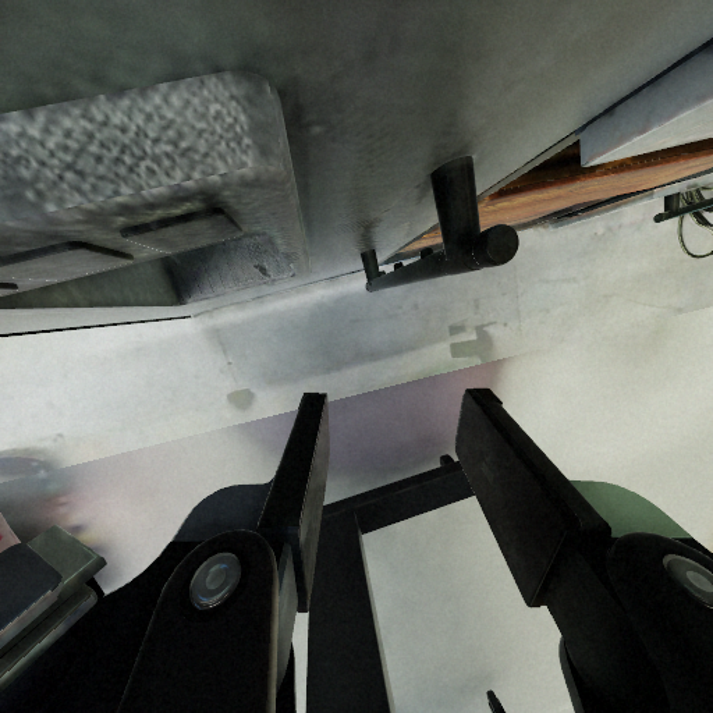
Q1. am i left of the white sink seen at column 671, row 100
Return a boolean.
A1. true

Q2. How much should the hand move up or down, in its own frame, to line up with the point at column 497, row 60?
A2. up: 8.0 cm

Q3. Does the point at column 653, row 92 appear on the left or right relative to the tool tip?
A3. right

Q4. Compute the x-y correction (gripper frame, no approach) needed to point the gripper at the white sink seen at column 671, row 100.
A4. right: 7.9 cm / up: 8.5 cm

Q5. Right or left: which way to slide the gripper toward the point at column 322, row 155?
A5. left

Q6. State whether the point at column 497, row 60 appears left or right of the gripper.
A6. right

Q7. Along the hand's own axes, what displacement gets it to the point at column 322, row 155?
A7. left: 1.9 cm / up: 6.9 cm / forward: 1.9 cm

